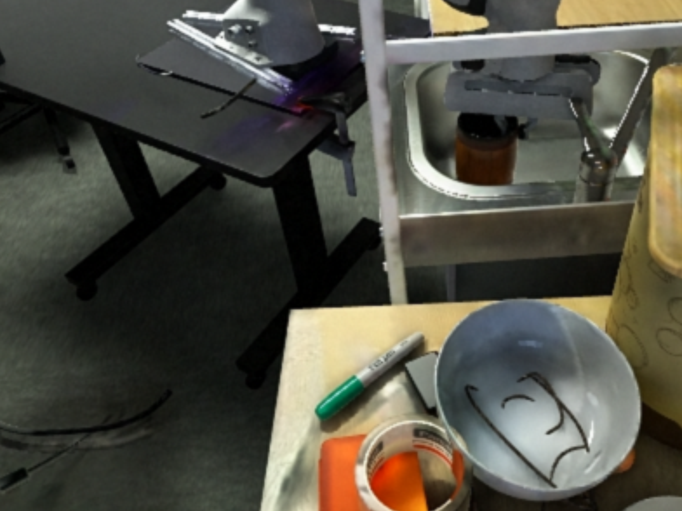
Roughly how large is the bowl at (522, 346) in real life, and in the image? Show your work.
Actual span ≈ 18.3 cm
Opposite edges: (490, 304), (584, 491)
Span in pixels = √((584 - 490)² + (491 - 304)²) = 209 px
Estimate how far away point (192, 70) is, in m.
1.28
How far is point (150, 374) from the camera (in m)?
1.74
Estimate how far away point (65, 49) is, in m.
1.39
